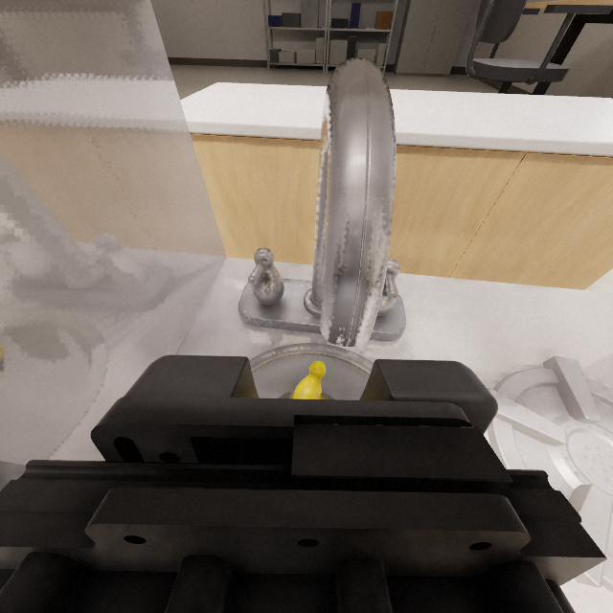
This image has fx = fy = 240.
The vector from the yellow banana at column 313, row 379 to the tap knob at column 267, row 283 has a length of 3.5 inches.
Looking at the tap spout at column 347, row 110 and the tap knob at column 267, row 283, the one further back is the tap knob.
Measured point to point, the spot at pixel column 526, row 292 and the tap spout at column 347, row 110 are 11.5 inches apart.
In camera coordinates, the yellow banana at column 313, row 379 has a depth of 5.9 inches.
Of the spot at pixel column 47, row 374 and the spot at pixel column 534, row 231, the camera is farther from the spot at pixel column 534, row 231.
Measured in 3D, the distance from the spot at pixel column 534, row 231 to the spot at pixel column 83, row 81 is 36.9 inches.
